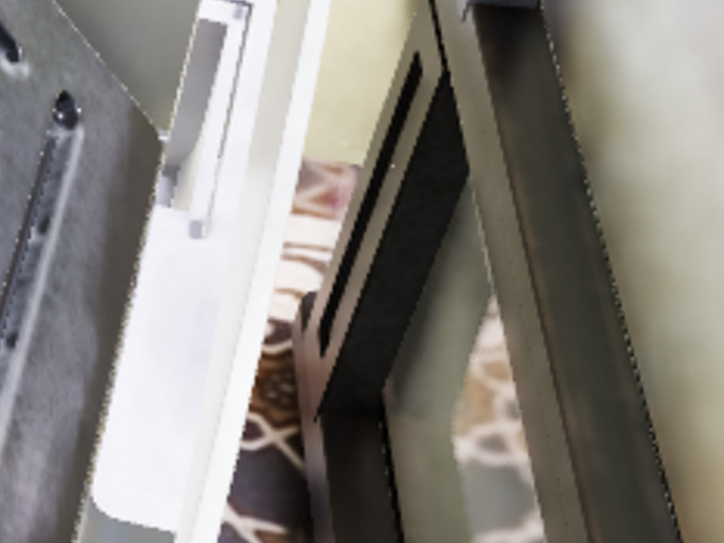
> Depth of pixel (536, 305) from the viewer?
504 millimetres
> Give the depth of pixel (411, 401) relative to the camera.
670 millimetres
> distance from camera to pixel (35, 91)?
716 millimetres
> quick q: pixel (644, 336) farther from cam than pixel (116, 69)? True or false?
False
